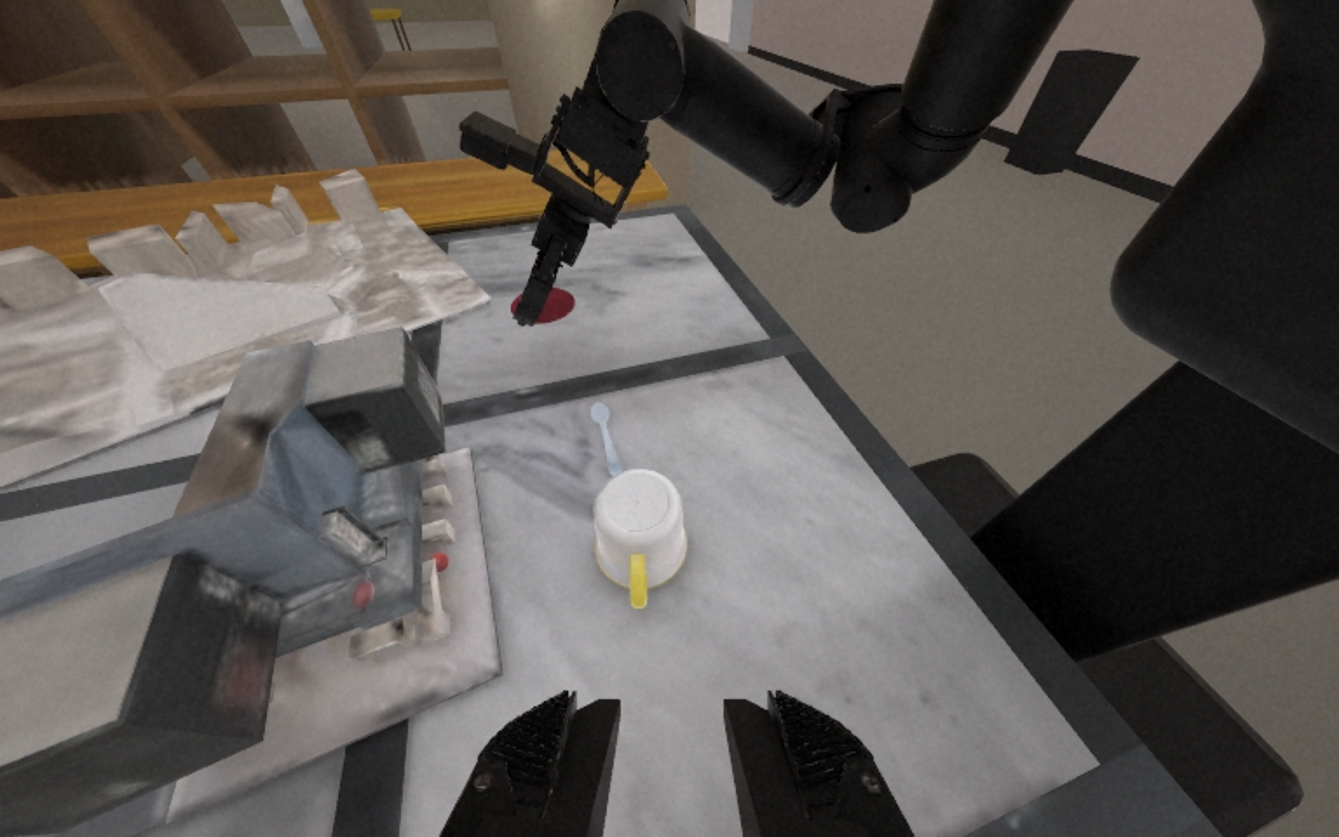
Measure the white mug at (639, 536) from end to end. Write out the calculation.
Physical size ≈ 12.8 cm
Edges: (637, 469), (643, 606)
Apparent size = √((643 - 637)² + (606 - 469)²) = 137 px
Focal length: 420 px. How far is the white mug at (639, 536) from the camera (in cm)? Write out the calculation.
Distance = focal length · physical size / apparent size = 420 · 12.8 / 137 = 39.2 cm
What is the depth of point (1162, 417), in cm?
32.3
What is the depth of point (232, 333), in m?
0.659
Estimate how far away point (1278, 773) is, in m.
0.516
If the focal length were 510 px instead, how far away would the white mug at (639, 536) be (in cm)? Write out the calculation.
Distance = focal length · physical size / apparent size = 510 · 12.8 / 137 = 47.6 cm
